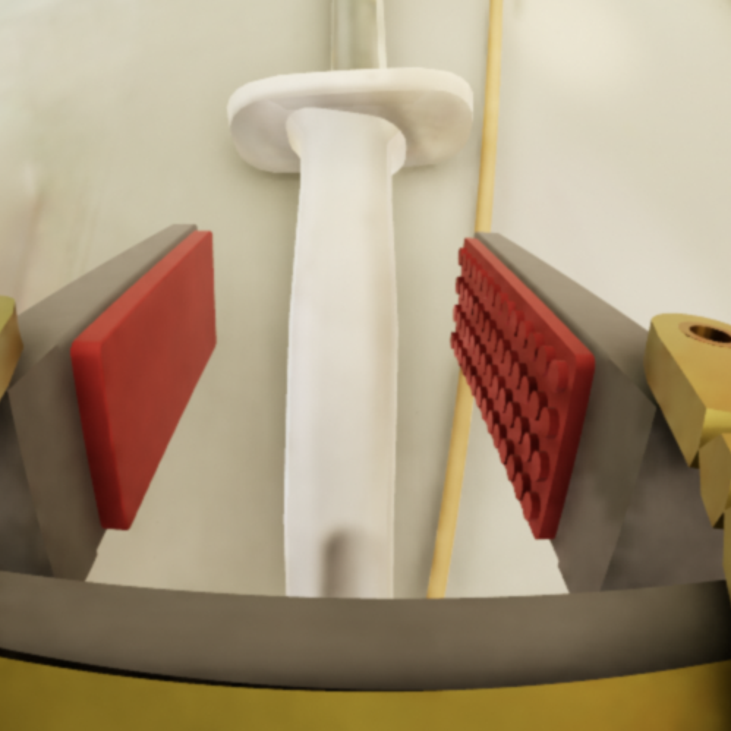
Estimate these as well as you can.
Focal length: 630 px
What's the spatial distance between the spot at (x=160, y=366) and the sharpening steel at (x=315, y=113)?

7.9 centimeters

From where the camera stands, is the sharpening steel at (x=315, y=113) or the bare bamboo skewer at (x=495, y=82) closer?

Closer: the sharpening steel

Between the spot at (x=6, y=643) and the spot at (x=369, y=538), what's closest to the camera?

The closer one is the spot at (x=6, y=643).

Report the depth value at the spot at (x=320, y=73).

Estimated at 13.4 centimeters.

Who's farther from the camera here, the spot at (x=648, y=572) or the spot at (x=381, y=560)?

That would be the spot at (x=381, y=560).

